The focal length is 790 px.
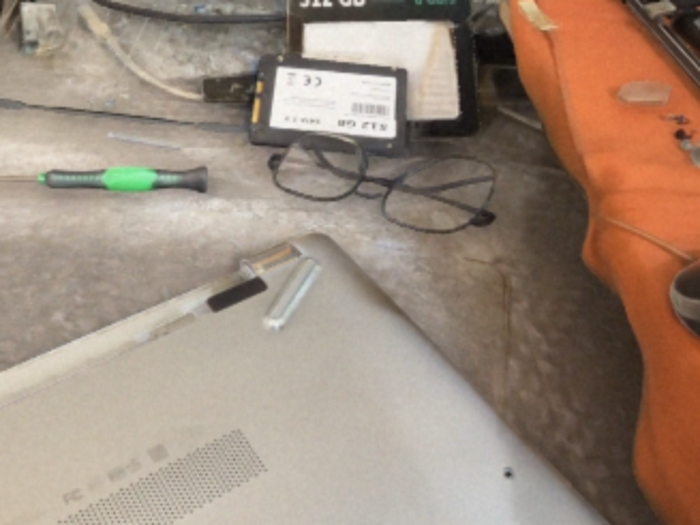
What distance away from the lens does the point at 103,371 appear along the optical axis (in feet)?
1.125

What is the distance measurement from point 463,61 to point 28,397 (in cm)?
35.7

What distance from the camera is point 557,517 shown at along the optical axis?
32.1 centimetres

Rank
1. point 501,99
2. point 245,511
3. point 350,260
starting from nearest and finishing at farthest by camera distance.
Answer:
1. point 245,511
2. point 350,260
3. point 501,99

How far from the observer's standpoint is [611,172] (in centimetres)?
34.6

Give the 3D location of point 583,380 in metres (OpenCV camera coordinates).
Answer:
(0.110, 0.055, 0.392)

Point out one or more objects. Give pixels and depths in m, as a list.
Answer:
- solid state drive [360, 116]: 0.507 m
- dark cable connector [242, 84]: 0.523 m
- dark framed eyeglasses [452, 204]: 0.459 m

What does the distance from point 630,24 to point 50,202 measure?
341mm

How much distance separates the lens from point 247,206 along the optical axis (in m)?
0.451

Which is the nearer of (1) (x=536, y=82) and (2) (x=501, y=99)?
(1) (x=536, y=82)

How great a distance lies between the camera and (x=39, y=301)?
15.33 inches

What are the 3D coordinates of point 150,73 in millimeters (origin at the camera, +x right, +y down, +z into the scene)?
(-135, -128, 523)

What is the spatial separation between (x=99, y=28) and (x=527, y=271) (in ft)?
1.054

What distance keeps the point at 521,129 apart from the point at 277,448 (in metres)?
0.303

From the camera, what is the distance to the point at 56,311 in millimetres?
386

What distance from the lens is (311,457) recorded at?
32.4cm

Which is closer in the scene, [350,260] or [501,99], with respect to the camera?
[350,260]

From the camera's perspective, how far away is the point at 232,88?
0.523 meters
